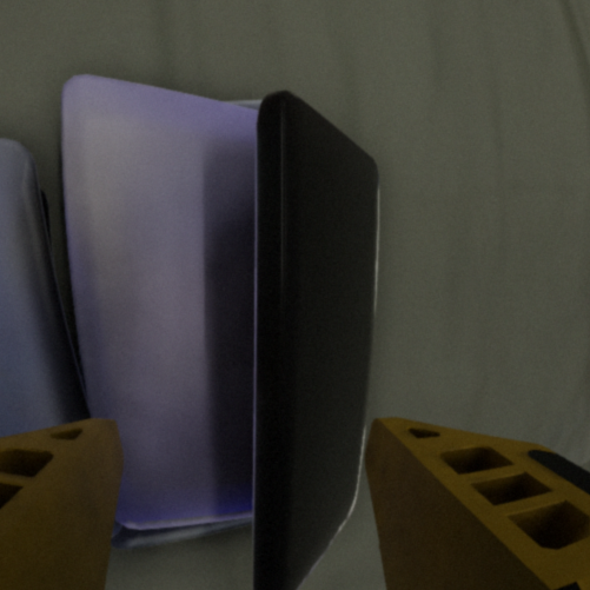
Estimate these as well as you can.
Looking through the camera, the black phone located at (319, 326) is about 5.2 in away.
The spot at pixel (212, 437) lies at roughly 6.0 in from the camera.
The spot at pixel (270, 209) sits 4.2 in from the camera.
From the viewpoint of this photo, the spot at pixel (369, 249) is 6.9 in away.
The camera sees the spot at pixel (458, 91) at a depth of 8.1 in.
From the viewpoint of this photo, the spot at pixel (283, 345) is 4.4 in away.
The 3D distance between the spot at pixel (212, 437) and the black phone located at (319, 326) comes to 2.3 in.
The nearer to the camera, of the spot at pixel (425, 200) and the spot at pixel (295, 80), is the spot at pixel (295, 80).
